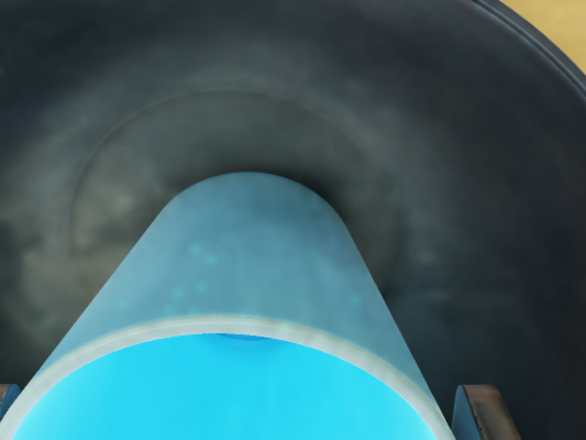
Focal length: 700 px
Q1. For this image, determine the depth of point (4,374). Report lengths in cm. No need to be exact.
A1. It's 18cm away.

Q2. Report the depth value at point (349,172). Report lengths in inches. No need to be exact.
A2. About 7in from the camera.

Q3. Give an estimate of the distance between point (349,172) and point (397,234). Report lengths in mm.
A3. My estimate is 22mm.

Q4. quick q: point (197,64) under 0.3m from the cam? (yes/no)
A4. yes

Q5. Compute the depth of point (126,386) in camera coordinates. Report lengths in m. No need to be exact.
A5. About 0.16m.

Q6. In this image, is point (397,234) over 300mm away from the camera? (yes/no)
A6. no

